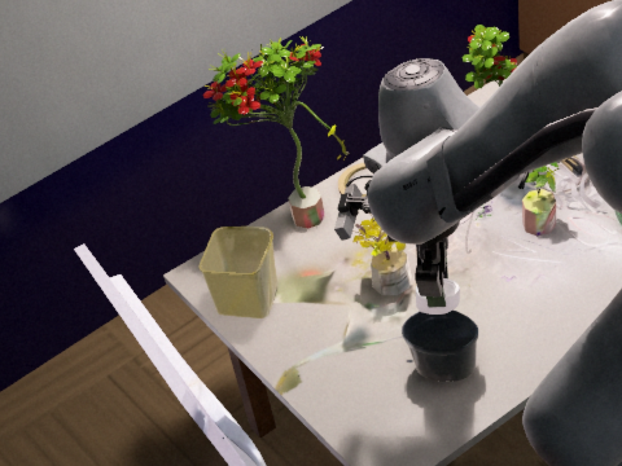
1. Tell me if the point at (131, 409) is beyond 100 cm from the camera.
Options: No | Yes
Yes
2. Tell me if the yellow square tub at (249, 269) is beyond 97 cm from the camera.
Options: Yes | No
Yes
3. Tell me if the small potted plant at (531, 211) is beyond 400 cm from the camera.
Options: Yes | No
No
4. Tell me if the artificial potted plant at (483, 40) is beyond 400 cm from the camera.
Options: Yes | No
No
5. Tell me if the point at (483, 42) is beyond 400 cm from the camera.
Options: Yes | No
No
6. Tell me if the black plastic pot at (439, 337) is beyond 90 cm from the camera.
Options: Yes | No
Yes
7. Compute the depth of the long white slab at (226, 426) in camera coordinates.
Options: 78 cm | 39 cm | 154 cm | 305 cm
154 cm
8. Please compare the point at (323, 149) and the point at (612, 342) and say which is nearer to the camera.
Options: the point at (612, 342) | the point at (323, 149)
the point at (612, 342)
